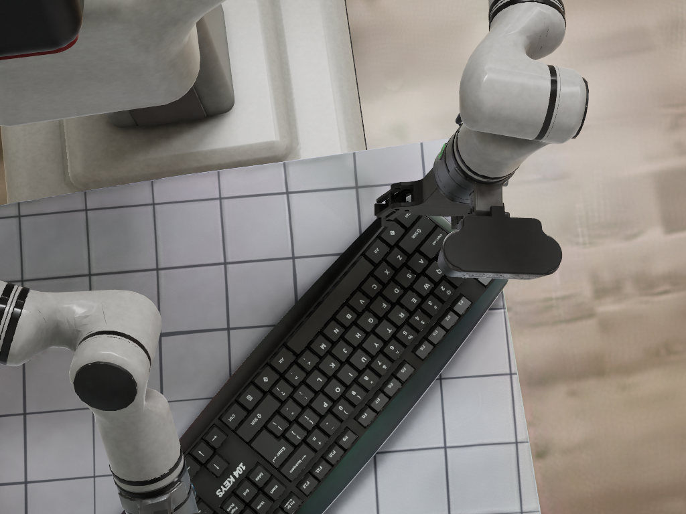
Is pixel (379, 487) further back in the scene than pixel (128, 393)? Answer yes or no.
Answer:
Yes
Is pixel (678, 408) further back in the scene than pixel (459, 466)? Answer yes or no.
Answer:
Yes
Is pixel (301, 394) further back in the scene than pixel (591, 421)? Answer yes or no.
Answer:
No
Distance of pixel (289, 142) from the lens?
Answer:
About 1.92 m
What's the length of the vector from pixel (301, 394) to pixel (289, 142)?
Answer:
About 0.59 m
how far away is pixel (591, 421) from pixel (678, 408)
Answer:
About 0.13 m
